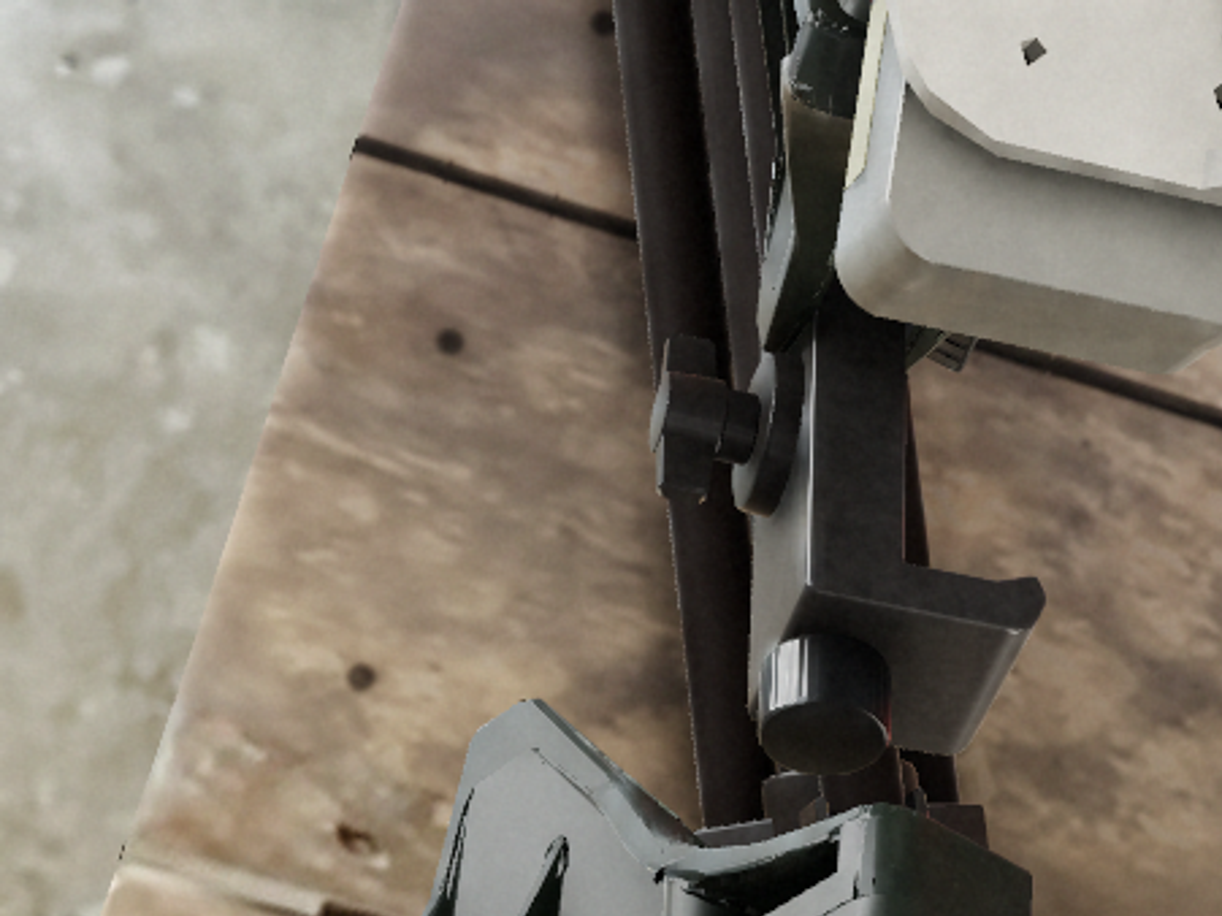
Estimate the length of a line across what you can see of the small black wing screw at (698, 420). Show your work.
True size ≈ 1.5 cm
Endpoints: (653, 412), (758, 431)
Apparent size = √((758 - 653)² + (431 - 412)²) = 107 px
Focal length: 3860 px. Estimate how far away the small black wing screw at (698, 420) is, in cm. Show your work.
Depth = focal length × true size / apparent size = 3860 × 1.5 / 107 = 54.1 cm
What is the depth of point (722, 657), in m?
0.725
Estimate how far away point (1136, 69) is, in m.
0.377
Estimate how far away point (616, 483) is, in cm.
75.0
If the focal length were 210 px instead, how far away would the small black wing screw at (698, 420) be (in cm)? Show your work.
Depth = focal length × true size / apparent size = 210 × 1.5 / 107 = 2.9 cm
